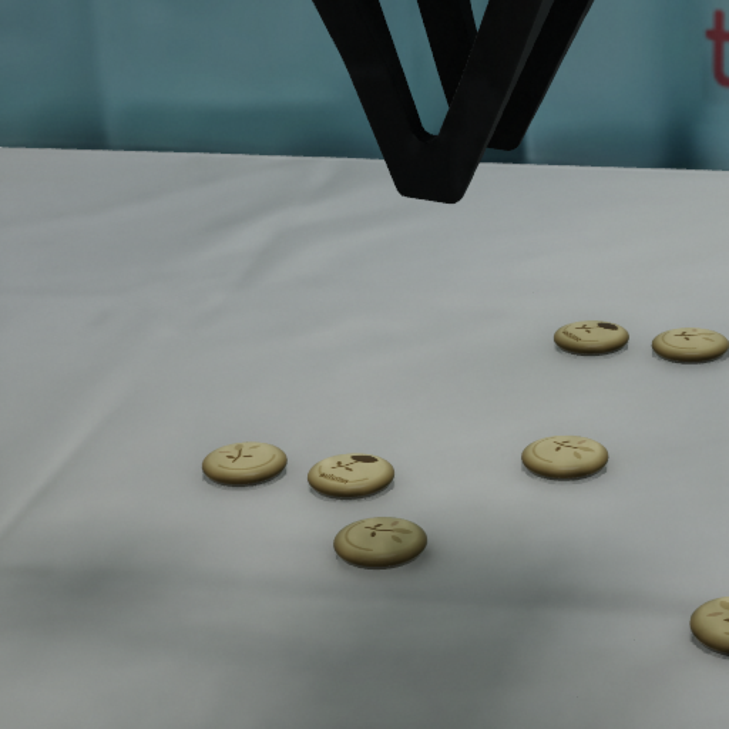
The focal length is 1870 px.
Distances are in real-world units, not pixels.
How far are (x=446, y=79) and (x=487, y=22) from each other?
0.219 ft

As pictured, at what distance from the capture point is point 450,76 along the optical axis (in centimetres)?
44.8

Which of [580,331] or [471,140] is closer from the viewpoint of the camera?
[471,140]

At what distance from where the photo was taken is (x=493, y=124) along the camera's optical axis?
1.312ft

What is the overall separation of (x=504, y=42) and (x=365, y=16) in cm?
3.2

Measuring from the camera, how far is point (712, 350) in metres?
0.602

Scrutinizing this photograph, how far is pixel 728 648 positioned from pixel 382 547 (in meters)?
0.098

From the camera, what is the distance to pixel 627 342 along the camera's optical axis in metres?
0.618

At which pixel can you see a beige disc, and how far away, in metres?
[219,469], 0.539 metres

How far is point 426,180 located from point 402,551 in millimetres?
117

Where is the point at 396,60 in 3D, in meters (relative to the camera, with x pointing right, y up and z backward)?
(0.007, 0.066, -0.405)

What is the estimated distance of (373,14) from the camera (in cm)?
39.9

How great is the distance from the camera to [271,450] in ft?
1.799

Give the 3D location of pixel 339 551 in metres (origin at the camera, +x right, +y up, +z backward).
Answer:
(-0.007, -0.049, -0.491)

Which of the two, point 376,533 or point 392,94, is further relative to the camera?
point 376,533

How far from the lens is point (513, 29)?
0.381 m

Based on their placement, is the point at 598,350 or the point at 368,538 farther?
the point at 598,350

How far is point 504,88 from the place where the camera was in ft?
1.288
